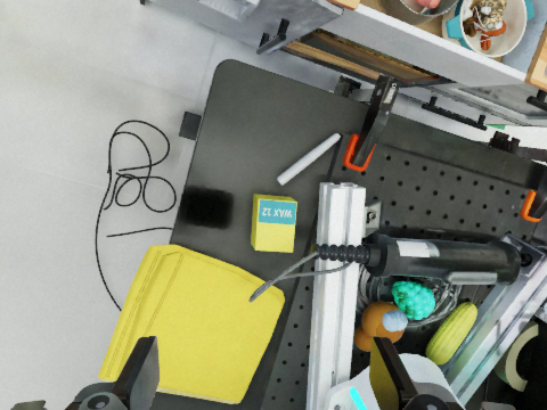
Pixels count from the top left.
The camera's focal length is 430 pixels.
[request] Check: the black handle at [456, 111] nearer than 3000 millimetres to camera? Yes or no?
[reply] Yes.
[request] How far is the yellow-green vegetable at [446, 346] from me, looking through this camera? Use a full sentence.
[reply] The yellow-green vegetable at [446, 346] has a depth from the camera of 553 millimetres.
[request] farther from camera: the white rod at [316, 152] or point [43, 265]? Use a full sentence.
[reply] Ranking the white rod at [316, 152] and point [43, 265] by depth, the farther comes out as point [43, 265].
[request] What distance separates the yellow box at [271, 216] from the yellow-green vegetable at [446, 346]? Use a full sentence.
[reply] Going straight from the yellow box at [271, 216] to the yellow-green vegetable at [446, 346] covers 291 millimetres.
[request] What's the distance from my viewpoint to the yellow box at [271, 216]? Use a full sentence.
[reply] The distance between the camera and the yellow box at [271, 216] comes out to 475 millimetres.
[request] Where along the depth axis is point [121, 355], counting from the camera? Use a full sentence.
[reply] In this image, the depth of point [121, 355] is roughly 497 millimetres.
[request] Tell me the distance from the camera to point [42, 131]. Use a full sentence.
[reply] The image puts point [42, 131] at a depth of 1077 millimetres.
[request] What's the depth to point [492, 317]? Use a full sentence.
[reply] In camera coordinates, point [492, 317] has a depth of 562 millimetres.
